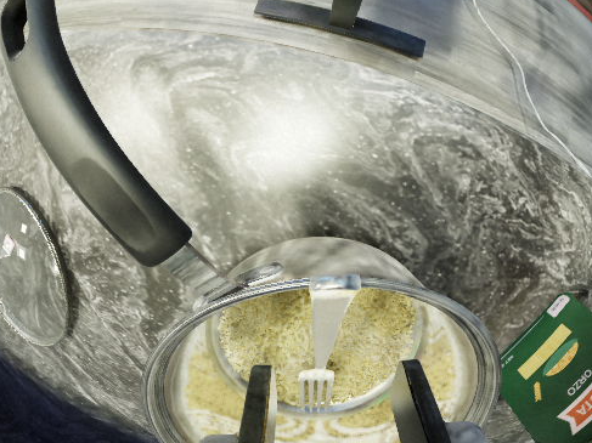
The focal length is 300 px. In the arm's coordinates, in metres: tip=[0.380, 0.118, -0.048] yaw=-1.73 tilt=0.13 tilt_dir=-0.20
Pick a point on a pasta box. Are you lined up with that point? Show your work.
Pasta box: at (584, 378)
Where the gripper would land: (328, 329)
Offset right in the image: about 0.201 m
Offset up in the image: about -0.072 m
Image right, in the arm's axes = (cos(yaw), sin(yaw)) = (cos(-1.73), sin(-1.73)) = (-0.159, -0.987)
Image up, in the arm's axes = (-sin(yaw), cos(yaw)) = (0.987, -0.159)
Move = offset right * image right + offset up * image up = 0.201 * (-0.159, -0.987) + (-0.072) * (0.987, -0.159) = (-0.103, -0.187) m
Goal = tip + move = (0.380, 0.118) + (-0.103, -0.187) = (0.277, -0.069) m
Length of the move = sqrt((-0.103)^2 + (-0.187)^2) = 0.213 m
Lined up (within 0.02 m)? 0.213 >= 0.02, so no
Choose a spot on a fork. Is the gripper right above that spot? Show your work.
Fork: at (323, 293)
Where the gripper would land: (328, 329)
Offset right in the image: about -0.005 m
Offset up in the image: about 0.031 m
Image right, in the arm's axes = (cos(yaw), sin(yaw)) = (cos(-1.73), sin(-1.73)) = (-0.159, -0.987)
Image up, in the arm's axes = (-sin(yaw), cos(yaw)) = (0.987, -0.159)
Move = offset right * image right + offset up * image up = -0.005 * (-0.159, -0.987) + 0.031 * (0.987, -0.159) = (0.031, 0.000) m
Goal = tip + move = (0.380, 0.118) + (0.031, 0.000) = (0.411, 0.118) m
Length of the move = sqrt(0.031^2 + 0.000^2) = 0.031 m
Lined up (within 0.02 m)? 0.031 >= 0.02, so no
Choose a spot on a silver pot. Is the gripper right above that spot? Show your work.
Silver pot: at (178, 402)
Where the gripper would land: (328, 329)
Offset right in the image: about -0.082 m
Offset up in the image: about -0.054 m
Image right, in the arm's axes = (cos(yaw), sin(yaw)) = (cos(-1.73), sin(-1.73)) = (-0.159, -0.987)
Image up, in the arm's axes = (-sin(yaw), cos(yaw)) = (0.987, -0.159)
Move = offset right * image right + offset up * image up = -0.082 * (-0.159, -0.987) + (-0.054) * (0.987, -0.159) = (-0.040, 0.090) m
Goal = tip + move = (0.380, 0.118) + (-0.040, 0.090) = (0.340, 0.208) m
Length of the move = sqrt((-0.040)^2 + 0.090^2) = 0.098 m
Lined up (within 0.02 m)? 0.098 >= 0.02, so no
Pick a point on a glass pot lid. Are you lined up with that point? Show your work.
Glass pot lid: at (13, 282)
Where the gripper would land: (328, 329)
Offset right in the image: about -0.274 m
Offset up in the image: about -0.019 m (measured parallel to the ground, though from here the point appears above the landing spot)
Image right, in the arm's axes = (cos(yaw), sin(yaw)) = (cos(-1.73), sin(-1.73)) = (-0.159, -0.987)
Image up, in the arm's axes = (-sin(yaw), cos(yaw)) = (0.987, -0.159)
Move = offset right * image right + offset up * image up = -0.274 * (-0.159, -0.987) + (-0.019) * (0.987, -0.159) = (0.025, 0.273) m
Goal = tip + move = (0.380, 0.118) + (0.025, 0.273) = (0.405, 0.391) m
Length of the move = sqrt(0.025^2 + 0.273^2) = 0.274 m
Lined up (within 0.02 m)? 0.274 >= 0.02, so no
